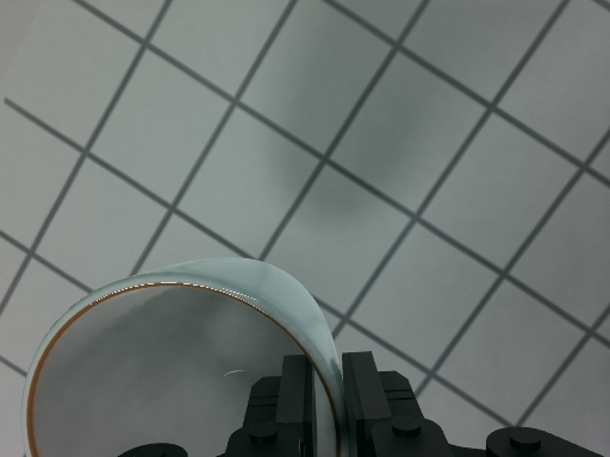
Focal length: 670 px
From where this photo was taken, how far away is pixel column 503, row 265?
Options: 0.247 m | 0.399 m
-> 0.247 m
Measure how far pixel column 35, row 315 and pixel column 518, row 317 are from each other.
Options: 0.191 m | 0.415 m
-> 0.191 m
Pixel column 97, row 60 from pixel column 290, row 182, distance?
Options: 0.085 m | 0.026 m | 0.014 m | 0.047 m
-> 0.085 m
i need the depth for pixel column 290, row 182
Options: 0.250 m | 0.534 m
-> 0.250 m
